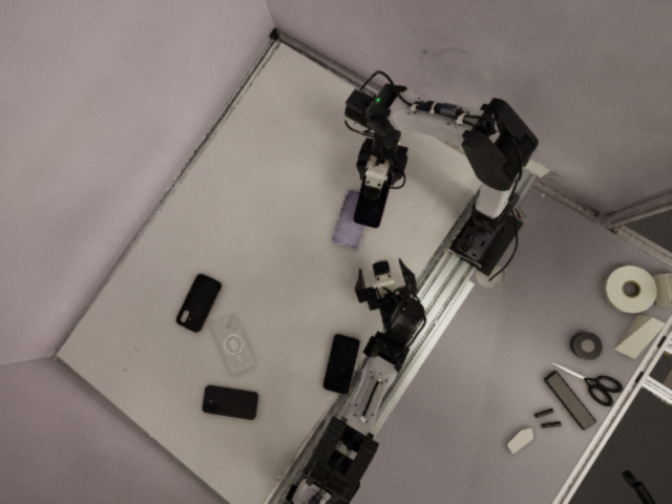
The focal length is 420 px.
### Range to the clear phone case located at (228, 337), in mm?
About 1121 mm.

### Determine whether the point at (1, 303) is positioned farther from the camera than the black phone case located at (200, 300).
No.

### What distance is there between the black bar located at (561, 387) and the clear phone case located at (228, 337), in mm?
About 844 mm.

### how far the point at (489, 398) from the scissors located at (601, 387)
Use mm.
About 258 mm.

